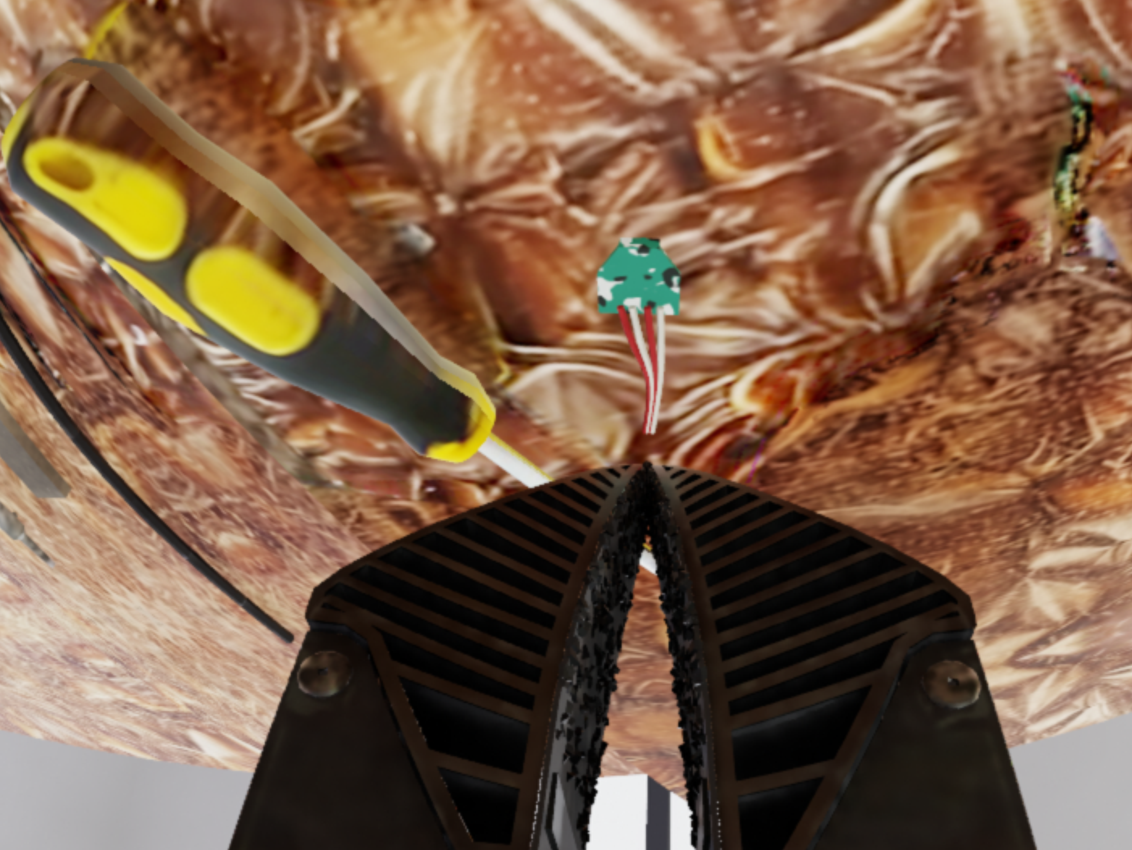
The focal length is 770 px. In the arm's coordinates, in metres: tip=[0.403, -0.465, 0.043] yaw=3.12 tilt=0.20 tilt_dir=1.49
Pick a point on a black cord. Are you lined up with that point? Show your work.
Black cord: at (33, 380)
Spot straight below the gripper: (655, 281)
Error right in the image ~ -0.206 m
Error up in the image ~ -0.054 m
Image right, in the arm's axes = (cos(yaw), sin(yaw)) = (cos(3.12), sin(3.12)) = (-1.000, 0.022)
Image up, in the arm's axes = (-sin(yaw), cos(yaw)) = (-0.022, -1.000)
Move = error right * image right + error up * image up = -0.206 * (-1.000, 0.022) + (-0.054) * (-0.022, -1.000) = (0.207, 0.049) m
Target = tip + move = (0.403, -0.465) + (0.207, 0.049) = (0.610, -0.416) m
Length of the move = sqrt(0.207**2 + 0.049**2) = 0.213 m
Lined up (within 0.02 m)? 0.213 >= 0.02, so no
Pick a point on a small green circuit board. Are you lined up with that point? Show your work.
Small green circuit board: at (645, 283)
Spot straight below the gripper: (655, 281)
Error right in the image ~ -0.002 m
Error up in the image ~ -0.001 m
Image right, in the arm's axes = (cos(yaw), sin(yaw)) = (cos(3.12), sin(3.12)) = (-1.000, 0.022)
Image up, in the arm's axes = (-sin(yaw), cos(yaw)) = (-0.022, -1.000)
Move = error right * image right + error up * image up = -0.002 * (-1.000, 0.022) + (-0.001) * (-0.022, -1.000) = (0.002, 0.001) m
Target = tip + move = (0.403, -0.465) + (0.002, 0.001) = (0.405, -0.464) m
Length of the move = sqrt(0.002**2 + 0.001**2) = 0.002 m
Lined up (within 0.02 m)? 0.002 < 0.02, so yes
